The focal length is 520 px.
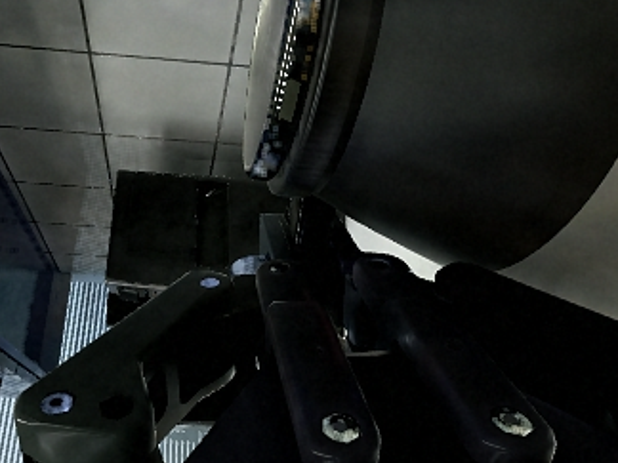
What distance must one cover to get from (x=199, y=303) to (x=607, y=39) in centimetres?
9.2

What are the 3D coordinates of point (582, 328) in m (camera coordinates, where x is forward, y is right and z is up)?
(0.116, 0.053, -0.019)

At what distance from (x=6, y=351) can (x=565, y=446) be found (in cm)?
103.9

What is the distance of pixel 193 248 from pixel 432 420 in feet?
2.23

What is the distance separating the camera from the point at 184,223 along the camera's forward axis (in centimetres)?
75.4

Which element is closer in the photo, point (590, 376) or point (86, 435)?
point (86, 435)

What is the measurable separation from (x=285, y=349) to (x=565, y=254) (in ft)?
0.23

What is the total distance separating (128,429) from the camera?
7.8 cm

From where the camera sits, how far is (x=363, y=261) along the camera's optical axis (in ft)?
0.45

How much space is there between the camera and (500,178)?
0.385ft

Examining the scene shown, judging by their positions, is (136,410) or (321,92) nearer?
(136,410)

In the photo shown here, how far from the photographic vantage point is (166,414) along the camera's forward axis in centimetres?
10.8

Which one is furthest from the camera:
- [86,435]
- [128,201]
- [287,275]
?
[128,201]

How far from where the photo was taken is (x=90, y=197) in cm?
107.0

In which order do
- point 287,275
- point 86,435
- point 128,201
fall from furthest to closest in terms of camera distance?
point 128,201 > point 287,275 > point 86,435

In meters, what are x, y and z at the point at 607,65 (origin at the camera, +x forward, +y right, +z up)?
(0.105, 0.052, 0.030)

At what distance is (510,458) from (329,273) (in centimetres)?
8.4

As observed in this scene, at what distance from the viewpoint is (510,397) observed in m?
0.09

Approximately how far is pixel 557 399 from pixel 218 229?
68.5cm

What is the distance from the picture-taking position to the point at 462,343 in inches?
3.95

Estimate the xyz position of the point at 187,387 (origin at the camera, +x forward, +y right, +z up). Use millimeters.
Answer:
(120, -29, -37)

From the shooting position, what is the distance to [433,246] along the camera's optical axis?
0.14m

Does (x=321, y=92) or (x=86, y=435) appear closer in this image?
(x=86, y=435)
